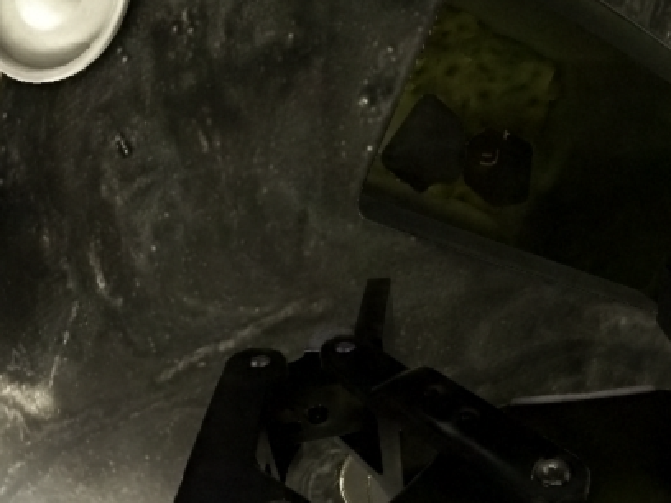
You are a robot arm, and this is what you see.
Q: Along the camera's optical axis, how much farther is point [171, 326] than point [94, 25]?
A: About 5.7 cm.
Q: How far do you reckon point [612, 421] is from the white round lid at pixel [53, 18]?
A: About 24.2 cm.
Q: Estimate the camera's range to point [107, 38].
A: About 19.1 cm.
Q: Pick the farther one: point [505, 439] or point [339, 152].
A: Point [339, 152].
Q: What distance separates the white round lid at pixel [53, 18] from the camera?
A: About 18.9 cm.
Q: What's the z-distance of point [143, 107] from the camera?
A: About 21.3 cm.
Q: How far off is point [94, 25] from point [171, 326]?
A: About 14.5 cm.
